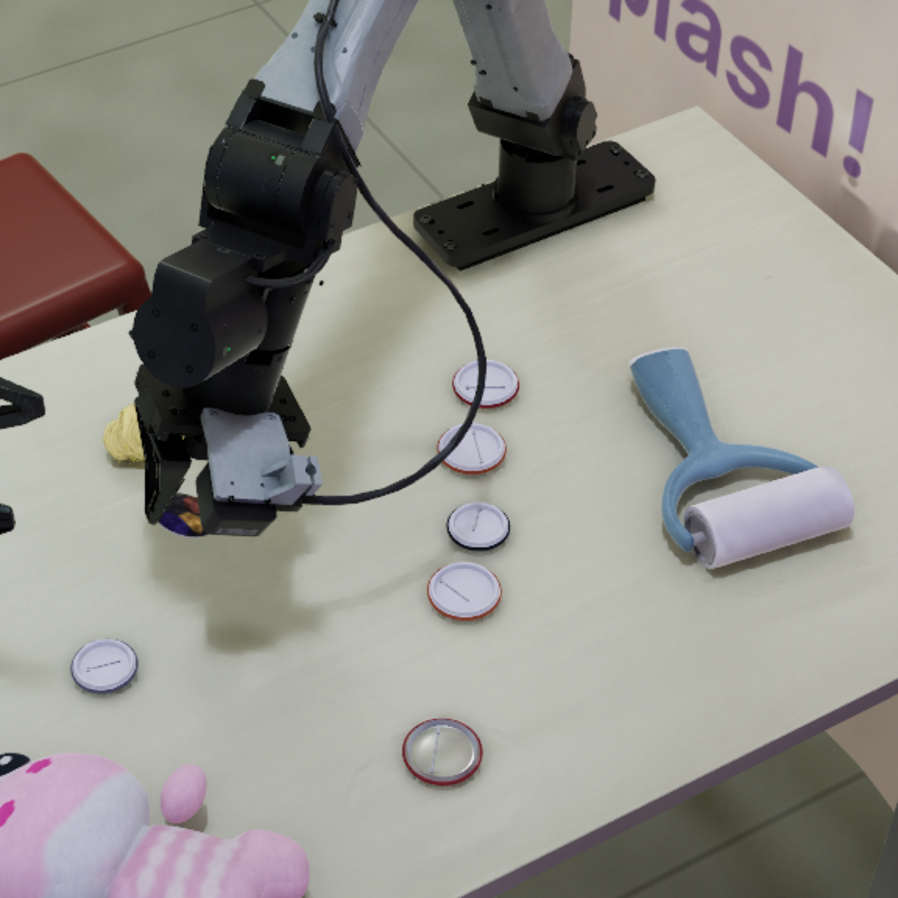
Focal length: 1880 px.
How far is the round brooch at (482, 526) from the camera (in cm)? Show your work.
Physical size ≈ 4.4 cm
Opposite edges: (446, 526), (509, 526)
Size in the image = 509 - 446 = 63 px
Distance = focal length × physical size / size in the image = 1880 × 4.4 / 63 = 131.3 cm
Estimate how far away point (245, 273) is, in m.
1.09
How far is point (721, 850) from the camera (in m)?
1.98
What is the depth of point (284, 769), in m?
1.18
